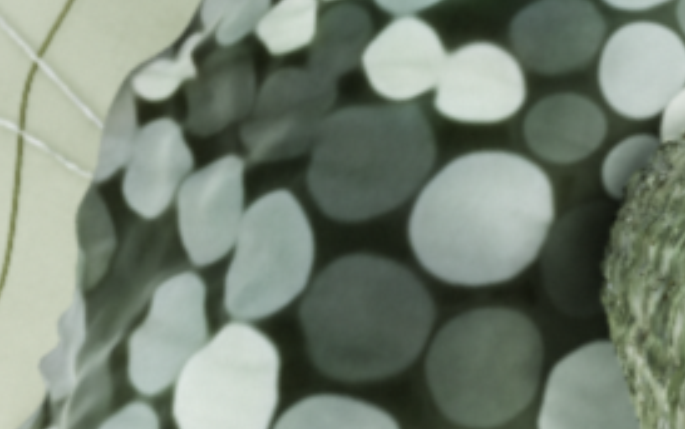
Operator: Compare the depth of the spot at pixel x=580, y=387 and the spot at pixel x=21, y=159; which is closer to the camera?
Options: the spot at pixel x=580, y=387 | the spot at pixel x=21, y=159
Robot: the spot at pixel x=580, y=387
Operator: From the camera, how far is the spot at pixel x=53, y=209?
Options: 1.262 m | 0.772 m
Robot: 1.262 m
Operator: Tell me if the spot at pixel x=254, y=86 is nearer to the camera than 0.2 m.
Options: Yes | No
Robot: No
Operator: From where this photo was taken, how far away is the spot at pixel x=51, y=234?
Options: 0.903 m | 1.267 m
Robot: 1.267 m
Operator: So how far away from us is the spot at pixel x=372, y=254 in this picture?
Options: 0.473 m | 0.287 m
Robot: 0.473 m
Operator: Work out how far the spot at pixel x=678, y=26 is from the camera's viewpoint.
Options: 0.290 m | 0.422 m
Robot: 0.422 m
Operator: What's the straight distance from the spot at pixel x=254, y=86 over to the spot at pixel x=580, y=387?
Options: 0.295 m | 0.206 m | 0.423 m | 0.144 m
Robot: 0.295 m
